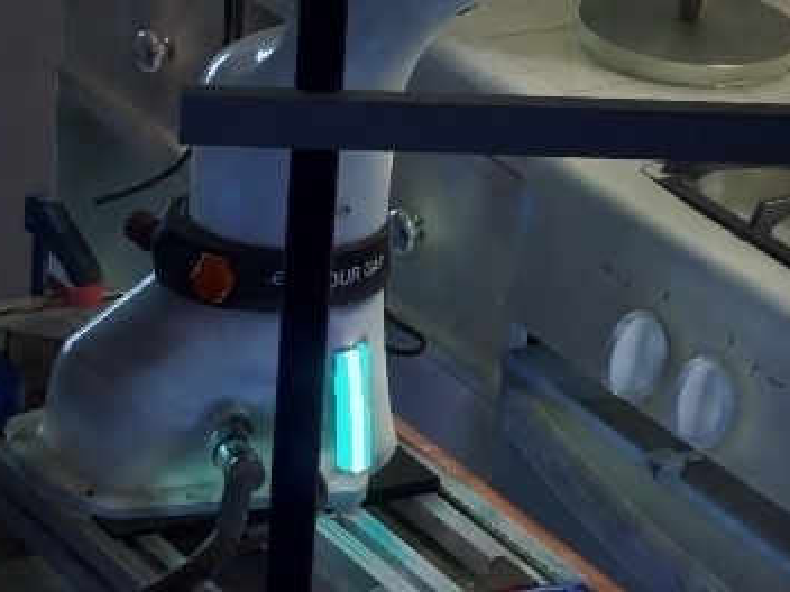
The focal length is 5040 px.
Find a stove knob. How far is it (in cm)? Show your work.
Location: (647, 333)
Endpoints: (619, 394), (657, 316)
Size in the image = √((657 − 619)² + (394 − 316)²) = 87 px
Physical size ≈ 5.3 cm
Distance = focal length × physical size ÷ size in the image = 5040 × 5.3 ÷ 87 = 307.0 cm
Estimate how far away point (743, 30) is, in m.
3.387
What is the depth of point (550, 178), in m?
3.193
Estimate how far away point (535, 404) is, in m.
3.206
